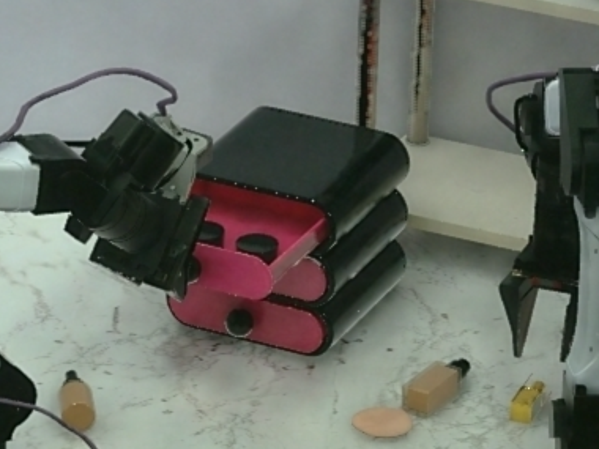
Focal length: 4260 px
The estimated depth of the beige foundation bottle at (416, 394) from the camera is 4.4m.
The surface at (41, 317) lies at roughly 4.6m from the camera.
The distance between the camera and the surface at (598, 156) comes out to 4.0m.
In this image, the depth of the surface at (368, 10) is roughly 4.6m.
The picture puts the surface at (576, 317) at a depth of 4.3m.
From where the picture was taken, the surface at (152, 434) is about 4.4m away.
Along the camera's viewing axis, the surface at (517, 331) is 4.3m out.
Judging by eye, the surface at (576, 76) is 4.0m from the camera.
